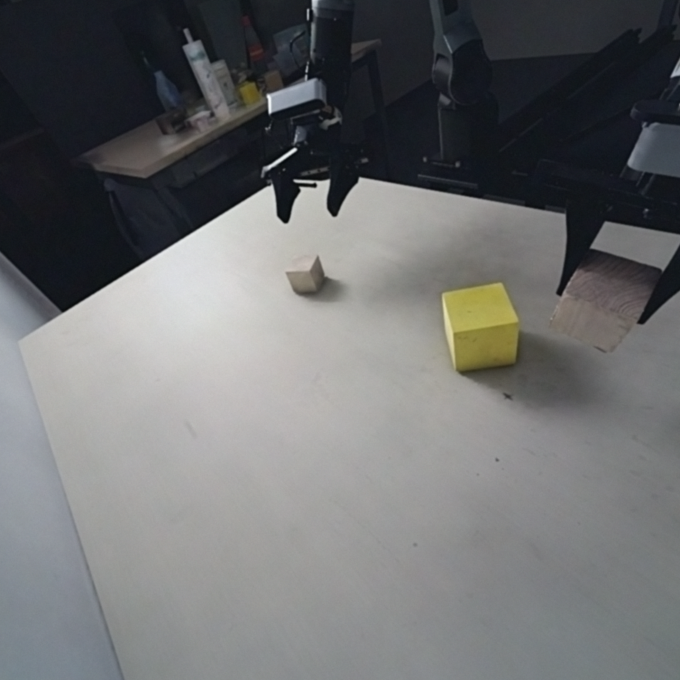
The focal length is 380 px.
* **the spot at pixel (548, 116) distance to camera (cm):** 74.2
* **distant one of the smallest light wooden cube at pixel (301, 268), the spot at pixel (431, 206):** spot at pixel (431, 206)
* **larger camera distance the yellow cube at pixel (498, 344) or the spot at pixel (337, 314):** spot at pixel (337, 314)
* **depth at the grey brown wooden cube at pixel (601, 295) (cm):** 27.6
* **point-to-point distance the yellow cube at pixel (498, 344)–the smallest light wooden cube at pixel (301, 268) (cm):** 29.0
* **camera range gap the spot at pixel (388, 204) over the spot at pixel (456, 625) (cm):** 42.7
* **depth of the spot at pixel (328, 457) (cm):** 37.2
